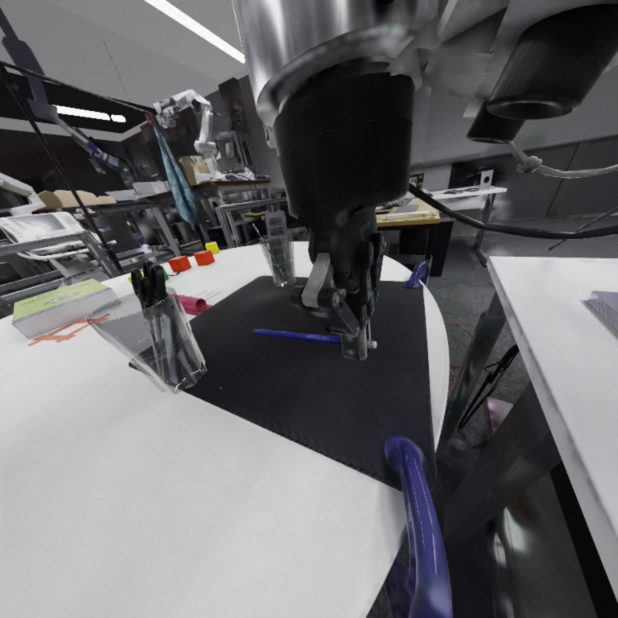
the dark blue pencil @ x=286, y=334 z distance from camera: 22.9 cm
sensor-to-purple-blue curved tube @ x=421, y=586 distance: 9.9 cm
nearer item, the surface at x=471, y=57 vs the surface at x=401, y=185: the surface at x=471, y=57
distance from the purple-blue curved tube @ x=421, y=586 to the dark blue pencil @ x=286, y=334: 19.1 cm
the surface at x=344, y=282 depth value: 12.3 cm
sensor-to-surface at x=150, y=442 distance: 20.1 cm
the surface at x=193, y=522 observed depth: 14.4 cm
